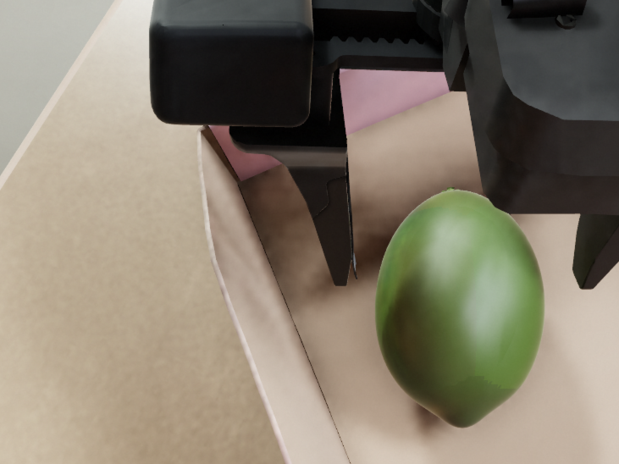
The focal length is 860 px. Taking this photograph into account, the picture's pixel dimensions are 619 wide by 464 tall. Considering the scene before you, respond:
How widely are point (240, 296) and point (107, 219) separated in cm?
14.6

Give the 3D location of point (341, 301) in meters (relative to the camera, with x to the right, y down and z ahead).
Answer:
(0.013, 0.027, 0.339)

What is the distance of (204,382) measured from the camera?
1.115 ft

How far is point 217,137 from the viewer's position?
32.4 centimetres

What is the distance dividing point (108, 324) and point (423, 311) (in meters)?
0.143

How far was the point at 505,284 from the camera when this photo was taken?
27.4 centimetres

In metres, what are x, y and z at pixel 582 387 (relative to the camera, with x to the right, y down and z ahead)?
(0.099, 0.057, 0.313)

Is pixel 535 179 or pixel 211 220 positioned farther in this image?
pixel 211 220

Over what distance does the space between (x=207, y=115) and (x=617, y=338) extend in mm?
190

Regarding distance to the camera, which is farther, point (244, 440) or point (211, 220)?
point (244, 440)

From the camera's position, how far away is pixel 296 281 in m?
0.345

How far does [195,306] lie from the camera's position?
1.152 ft

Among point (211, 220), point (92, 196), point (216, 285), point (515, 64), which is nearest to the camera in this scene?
point (515, 64)

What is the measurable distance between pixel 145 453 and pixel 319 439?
9.7 cm

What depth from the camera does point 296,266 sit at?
347 mm

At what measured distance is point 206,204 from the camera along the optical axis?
0.863 ft

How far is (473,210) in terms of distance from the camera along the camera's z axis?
289 mm

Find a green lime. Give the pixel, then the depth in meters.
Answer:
(456,273), 0.274 meters
